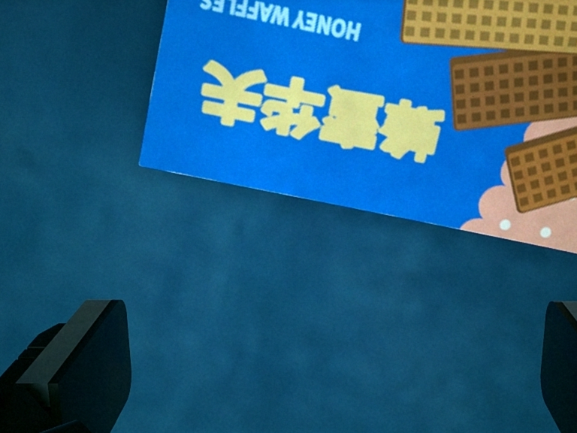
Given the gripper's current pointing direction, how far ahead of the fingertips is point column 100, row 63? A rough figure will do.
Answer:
12 cm along the approach axis.
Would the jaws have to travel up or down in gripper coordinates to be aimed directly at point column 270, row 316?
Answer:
Shift down.
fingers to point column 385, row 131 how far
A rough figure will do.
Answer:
It measures 9 cm.
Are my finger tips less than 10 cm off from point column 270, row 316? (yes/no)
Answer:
No
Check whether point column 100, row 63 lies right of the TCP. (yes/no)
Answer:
No
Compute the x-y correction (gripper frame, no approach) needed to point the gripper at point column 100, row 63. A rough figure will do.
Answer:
Shift 8 cm left and 5 cm up.
